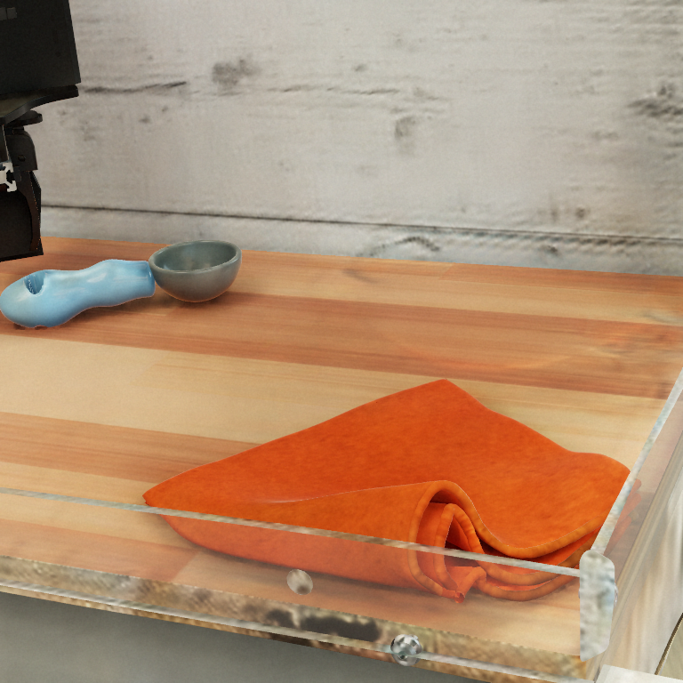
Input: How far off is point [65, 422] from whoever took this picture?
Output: 44.1 centimeters
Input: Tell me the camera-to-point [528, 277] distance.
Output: 53.5 centimeters
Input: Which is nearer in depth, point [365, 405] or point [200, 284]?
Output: point [365, 405]
